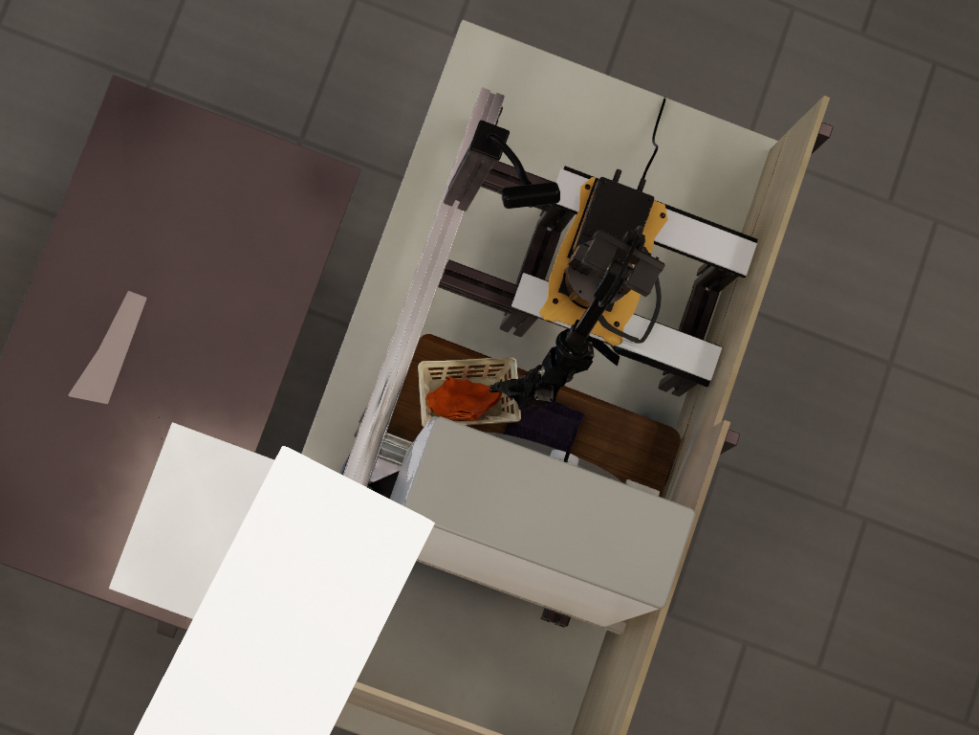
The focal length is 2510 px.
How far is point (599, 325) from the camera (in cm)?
381.2
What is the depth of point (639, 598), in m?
3.37
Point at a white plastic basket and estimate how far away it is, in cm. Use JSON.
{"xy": [510, 362], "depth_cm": 379.1}
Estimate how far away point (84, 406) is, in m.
3.91
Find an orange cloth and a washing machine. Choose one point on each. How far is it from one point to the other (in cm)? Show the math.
Orange cloth: pixel (443, 404), depth: about 379.0 cm
Washing machine: pixel (579, 524), depth: about 337.1 cm
Gap across the image: about 24.7 cm
Depth gap = 379.0 - 337.1 = 41.9 cm
Distance = sqrt(gap across the image^2 + depth gap^2) = sqrt(24.7^2 + 41.9^2) = 48.6 cm
